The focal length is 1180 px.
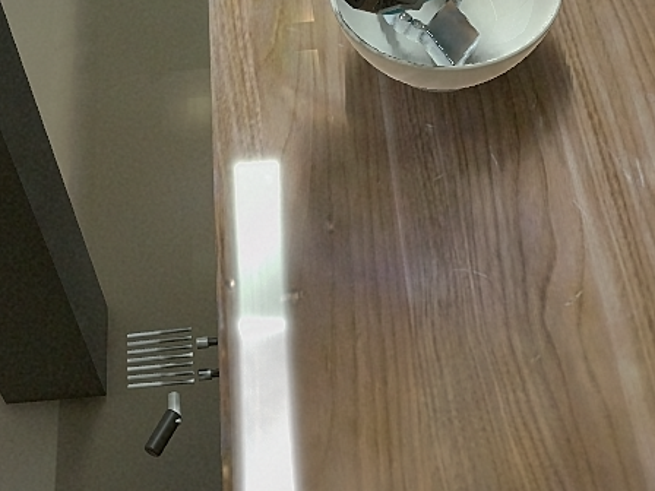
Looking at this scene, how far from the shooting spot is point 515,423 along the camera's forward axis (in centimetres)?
63.0

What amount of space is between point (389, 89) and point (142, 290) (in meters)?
1.009

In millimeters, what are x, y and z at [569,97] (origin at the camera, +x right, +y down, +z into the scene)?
(152, -93, 752)

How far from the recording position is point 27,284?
1.359 meters

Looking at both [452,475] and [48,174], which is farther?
[48,174]

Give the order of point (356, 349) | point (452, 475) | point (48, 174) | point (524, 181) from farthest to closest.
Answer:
point (48, 174) > point (524, 181) > point (356, 349) > point (452, 475)

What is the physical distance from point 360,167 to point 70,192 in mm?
1160

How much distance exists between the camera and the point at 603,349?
2.140ft

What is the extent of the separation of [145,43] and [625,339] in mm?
1457

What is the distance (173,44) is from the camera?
77.69 inches

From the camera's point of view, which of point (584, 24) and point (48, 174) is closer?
point (584, 24)

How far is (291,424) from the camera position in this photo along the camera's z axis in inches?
24.86

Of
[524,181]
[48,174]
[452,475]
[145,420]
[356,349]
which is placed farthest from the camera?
[145,420]

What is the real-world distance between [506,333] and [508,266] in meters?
0.044

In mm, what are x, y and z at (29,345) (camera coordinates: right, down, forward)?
(-378, 127, 1478)

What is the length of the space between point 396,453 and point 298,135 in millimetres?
221

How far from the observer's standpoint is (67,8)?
6.658 feet

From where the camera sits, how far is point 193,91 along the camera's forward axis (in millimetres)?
1914

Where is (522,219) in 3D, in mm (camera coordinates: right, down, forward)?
(114, -15, 701)

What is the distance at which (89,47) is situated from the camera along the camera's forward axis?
6.481ft

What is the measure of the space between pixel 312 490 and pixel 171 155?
1281mm

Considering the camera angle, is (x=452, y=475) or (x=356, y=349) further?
(x=356, y=349)

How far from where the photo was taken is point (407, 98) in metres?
0.755
